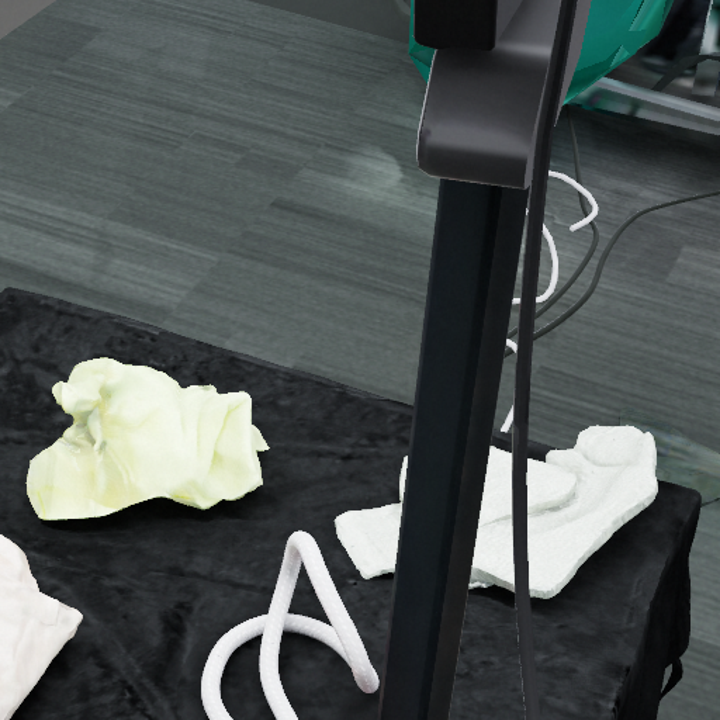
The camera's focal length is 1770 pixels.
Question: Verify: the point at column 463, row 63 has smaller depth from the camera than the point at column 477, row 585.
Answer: Yes.

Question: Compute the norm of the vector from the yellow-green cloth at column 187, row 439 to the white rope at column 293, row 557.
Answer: 0.164 m.

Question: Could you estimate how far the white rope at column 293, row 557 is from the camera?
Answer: 1.173 m.

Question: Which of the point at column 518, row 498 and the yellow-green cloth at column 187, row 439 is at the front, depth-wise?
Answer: The point at column 518, row 498.

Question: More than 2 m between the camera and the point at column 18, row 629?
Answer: No.

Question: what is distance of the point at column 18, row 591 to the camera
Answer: 1.155 m.

